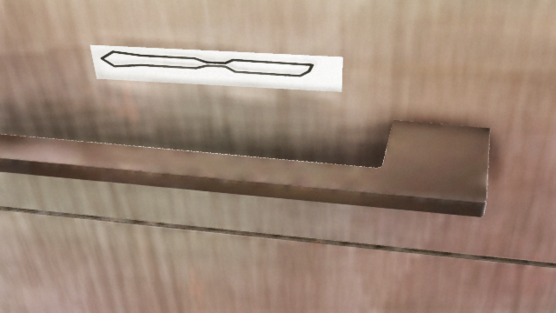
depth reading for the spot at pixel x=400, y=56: 37.0 centimeters
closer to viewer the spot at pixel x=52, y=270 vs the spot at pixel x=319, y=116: the spot at pixel x=319, y=116
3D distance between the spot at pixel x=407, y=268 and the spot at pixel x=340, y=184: 10.4 centimeters
